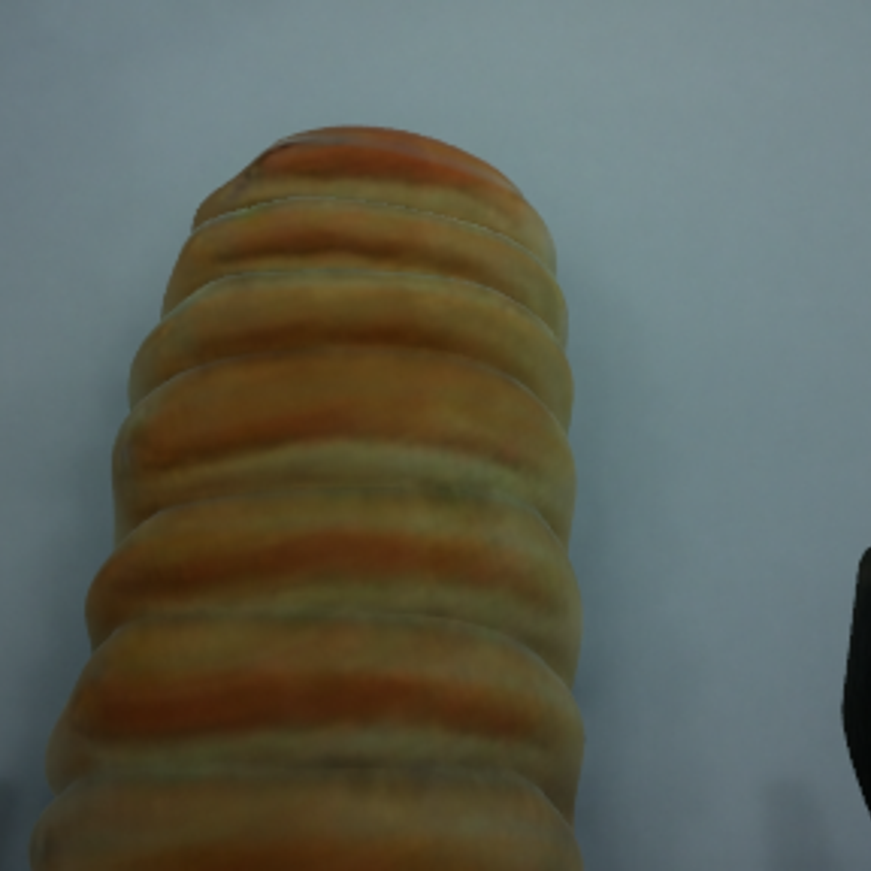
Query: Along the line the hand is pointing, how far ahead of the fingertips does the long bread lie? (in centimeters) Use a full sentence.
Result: The forward distance from the fingertips along the approach axis to the long bread is 3.8 cm.
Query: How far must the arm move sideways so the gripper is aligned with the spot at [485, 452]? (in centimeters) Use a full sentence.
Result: The side-to-side move that centers the gripper on the spot at [485, 452] is 1.4 cm to the right.
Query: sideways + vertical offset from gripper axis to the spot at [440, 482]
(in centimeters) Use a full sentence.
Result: The end effector points straight at the spot at [440, 482] after shifting 0.8 cm to the right and 0.1 cm up.
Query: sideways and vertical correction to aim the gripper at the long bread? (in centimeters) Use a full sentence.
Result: Before approaching the long bread, the arm must first move 0.1 cm to the right and 0.8 cm up.
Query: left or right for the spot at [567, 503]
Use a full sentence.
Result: For alignment with the spot at [567, 503], the direction of travel is right.
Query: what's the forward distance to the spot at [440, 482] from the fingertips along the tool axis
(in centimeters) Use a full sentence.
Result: Along where the gripper points, the separation between its tips and the spot at [440, 482] is 3.5 cm.
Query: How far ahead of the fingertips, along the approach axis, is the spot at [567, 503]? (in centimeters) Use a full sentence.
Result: Moving straight along its axis, the tool tip reaches the level of the spot at [567, 503] after 4.8 cm.
